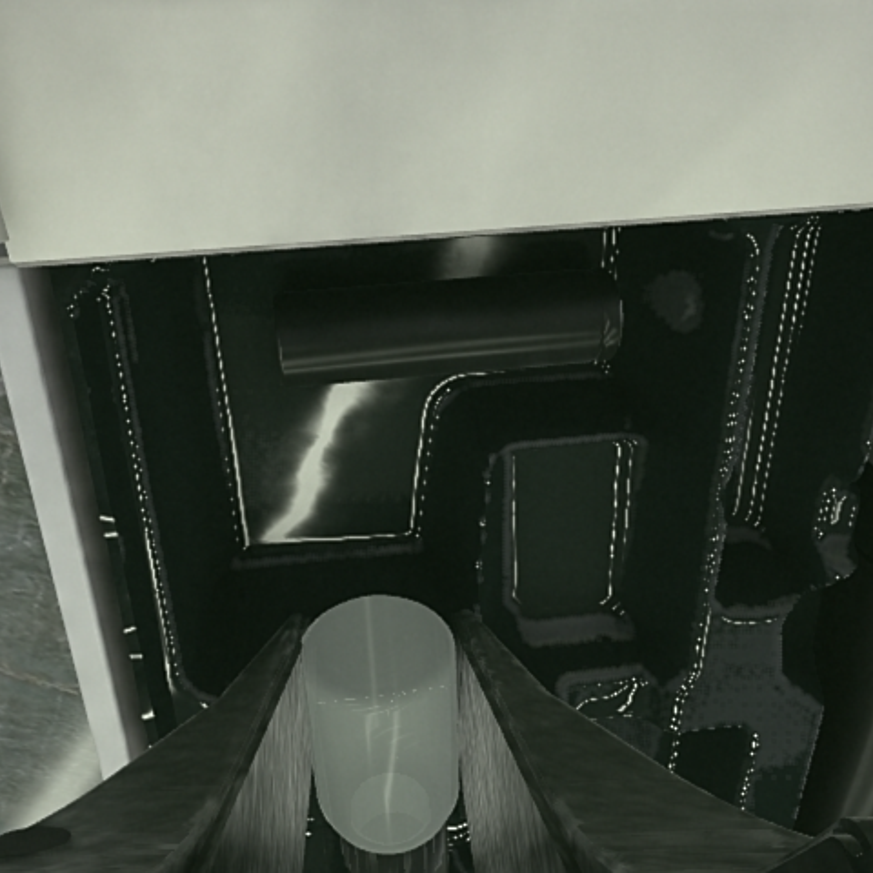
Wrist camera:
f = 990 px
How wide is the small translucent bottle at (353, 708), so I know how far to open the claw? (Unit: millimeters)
19 millimeters
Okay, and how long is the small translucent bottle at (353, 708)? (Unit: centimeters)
3.5 centimeters
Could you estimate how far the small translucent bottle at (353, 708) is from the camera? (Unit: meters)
0.117 meters
